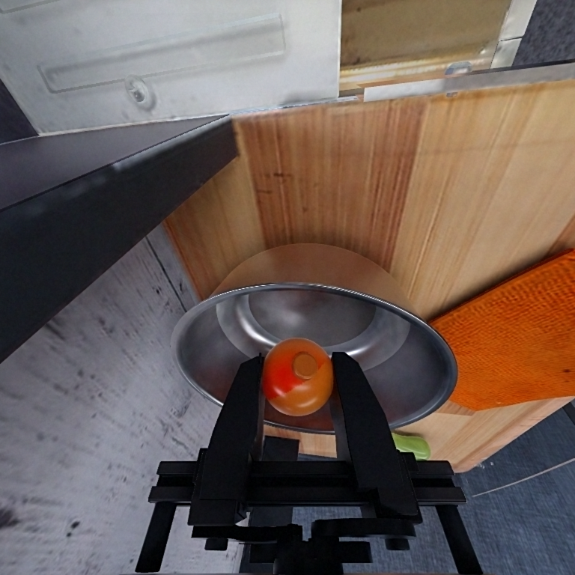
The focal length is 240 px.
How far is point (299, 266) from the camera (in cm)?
8.2
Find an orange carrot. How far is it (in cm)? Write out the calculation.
Location: (291, 367)
Edge pixels: (262, 376), (333, 376)
Size in pixels = 333 - 262 = 71 px
Physical size: about 3.0 cm
Distance from the camera = focal length * physical size / size in pixels = 240 * 3.0 / 71 = 10.1 cm
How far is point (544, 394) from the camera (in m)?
0.15
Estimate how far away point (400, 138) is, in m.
0.08
